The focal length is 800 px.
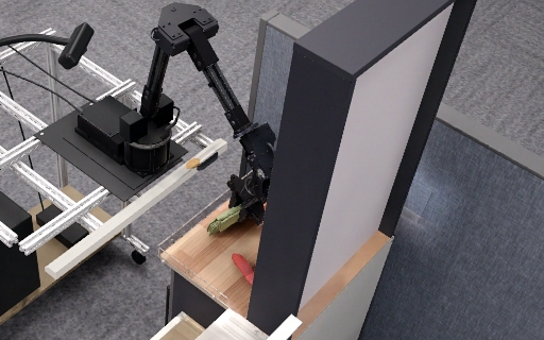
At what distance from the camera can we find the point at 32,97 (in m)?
2.555

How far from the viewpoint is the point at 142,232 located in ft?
7.279

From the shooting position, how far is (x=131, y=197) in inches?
59.14

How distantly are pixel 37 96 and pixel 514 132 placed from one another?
1599 mm

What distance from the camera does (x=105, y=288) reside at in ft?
6.792

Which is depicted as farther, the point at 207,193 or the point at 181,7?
the point at 207,193

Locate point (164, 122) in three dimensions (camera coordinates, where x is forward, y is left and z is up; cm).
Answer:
(152.1, 20.6, 9.0)

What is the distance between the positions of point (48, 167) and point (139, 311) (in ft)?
1.911

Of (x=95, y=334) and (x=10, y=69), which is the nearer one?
(x=95, y=334)

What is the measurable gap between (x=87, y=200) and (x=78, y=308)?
2.029ft

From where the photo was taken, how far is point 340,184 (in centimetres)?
118.0

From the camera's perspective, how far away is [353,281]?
1.446m

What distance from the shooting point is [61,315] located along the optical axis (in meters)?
1.997

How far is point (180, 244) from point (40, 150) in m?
1.112

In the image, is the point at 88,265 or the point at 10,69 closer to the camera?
the point at 88,265

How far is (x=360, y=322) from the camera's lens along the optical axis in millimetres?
1706

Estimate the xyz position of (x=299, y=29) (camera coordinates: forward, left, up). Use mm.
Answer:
(1546, -53, 273)

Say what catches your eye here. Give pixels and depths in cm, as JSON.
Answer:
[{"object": "green towel", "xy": [221, 225], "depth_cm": 142.3}, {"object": "red-handled utensil", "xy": [243, 261], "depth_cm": 140.3}, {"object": "white cupboard", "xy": [165, 330], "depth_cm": 143.8}]
